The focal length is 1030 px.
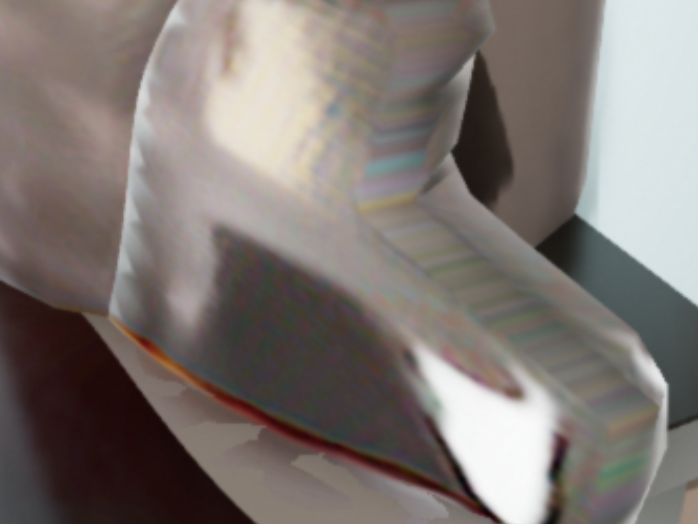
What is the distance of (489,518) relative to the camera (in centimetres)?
23.9

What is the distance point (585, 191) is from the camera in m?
0.993

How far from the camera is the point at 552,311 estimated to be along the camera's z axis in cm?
22.3

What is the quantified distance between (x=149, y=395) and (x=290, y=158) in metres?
0.084

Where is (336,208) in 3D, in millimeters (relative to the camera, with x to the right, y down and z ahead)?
(-3, -12, 232)

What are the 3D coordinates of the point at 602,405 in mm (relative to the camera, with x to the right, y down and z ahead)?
(53, 30, 210)

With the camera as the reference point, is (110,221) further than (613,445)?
Yes

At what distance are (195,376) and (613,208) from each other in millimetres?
803

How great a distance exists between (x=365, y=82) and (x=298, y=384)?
0.271ft

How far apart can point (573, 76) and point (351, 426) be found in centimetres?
14.3

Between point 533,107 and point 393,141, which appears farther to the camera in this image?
point 533,107

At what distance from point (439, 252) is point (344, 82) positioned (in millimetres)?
42

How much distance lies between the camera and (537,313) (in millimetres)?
221

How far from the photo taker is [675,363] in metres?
0.288

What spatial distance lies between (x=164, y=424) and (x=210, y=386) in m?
0.016

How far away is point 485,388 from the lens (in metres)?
0.226

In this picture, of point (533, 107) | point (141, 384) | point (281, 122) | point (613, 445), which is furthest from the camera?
point (533, 107)

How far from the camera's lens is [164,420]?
10.70 inches

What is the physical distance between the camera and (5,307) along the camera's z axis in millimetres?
319

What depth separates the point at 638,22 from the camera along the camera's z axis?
36.17 inches

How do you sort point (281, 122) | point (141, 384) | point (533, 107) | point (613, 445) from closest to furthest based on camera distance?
point (613, 445) < point (281, 122) < point (141, 384) < point (533, 107)

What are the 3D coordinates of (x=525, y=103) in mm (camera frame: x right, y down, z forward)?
(54, -49, 311)

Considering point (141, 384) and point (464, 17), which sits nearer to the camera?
point (464, 17)
